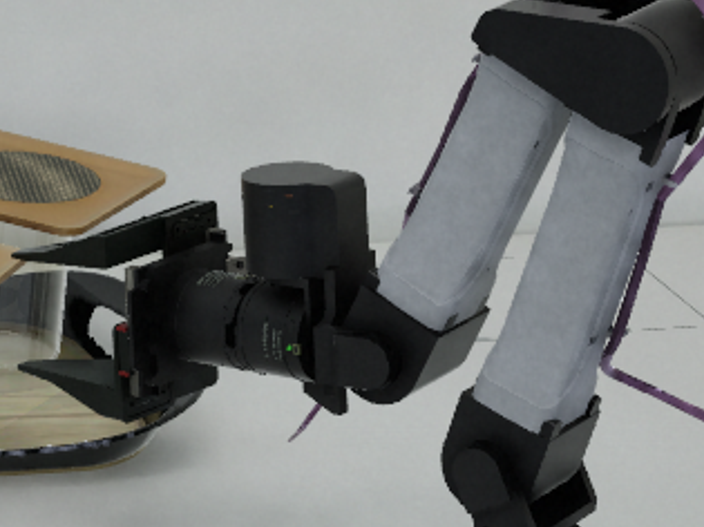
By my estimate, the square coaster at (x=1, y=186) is 3.43 metres from the camera.
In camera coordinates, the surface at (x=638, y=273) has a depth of 3.03 metres.
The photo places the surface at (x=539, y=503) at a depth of 3.11 metres.
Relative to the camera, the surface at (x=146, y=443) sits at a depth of 3.35 metres.
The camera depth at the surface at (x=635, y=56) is 2.93 metres.
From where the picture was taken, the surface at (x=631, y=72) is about 2.94 metres away.
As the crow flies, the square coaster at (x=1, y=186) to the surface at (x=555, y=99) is 0.56 metres.
